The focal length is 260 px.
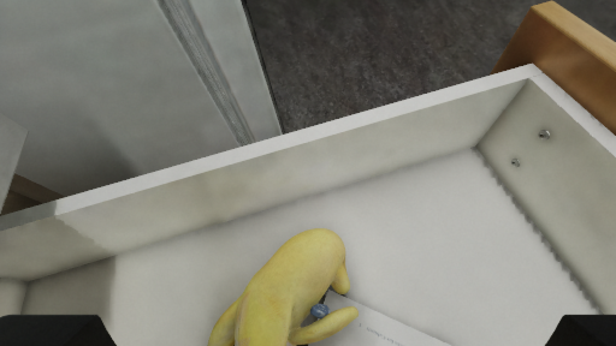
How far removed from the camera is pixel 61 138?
272 mm

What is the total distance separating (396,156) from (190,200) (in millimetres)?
191

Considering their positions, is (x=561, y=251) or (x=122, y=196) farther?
(x=561, y=251)

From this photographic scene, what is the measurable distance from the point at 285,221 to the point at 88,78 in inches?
8.56

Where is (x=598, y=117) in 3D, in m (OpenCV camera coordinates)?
(0.199, -0.038, 0.179)

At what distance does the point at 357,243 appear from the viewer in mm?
246

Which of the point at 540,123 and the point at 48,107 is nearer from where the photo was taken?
the point at 540,123

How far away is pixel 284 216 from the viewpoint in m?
0.266

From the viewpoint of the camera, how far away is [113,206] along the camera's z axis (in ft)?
0.637

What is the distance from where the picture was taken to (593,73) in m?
0.175

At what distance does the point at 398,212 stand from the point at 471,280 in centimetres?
8.0

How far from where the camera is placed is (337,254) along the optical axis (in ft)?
0.669

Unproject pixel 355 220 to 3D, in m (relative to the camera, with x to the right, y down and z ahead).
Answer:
(0.047, 0.047, 0.257)

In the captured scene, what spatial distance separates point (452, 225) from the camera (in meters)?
0.246

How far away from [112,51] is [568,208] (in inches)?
15.24

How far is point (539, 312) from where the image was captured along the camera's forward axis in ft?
0.675
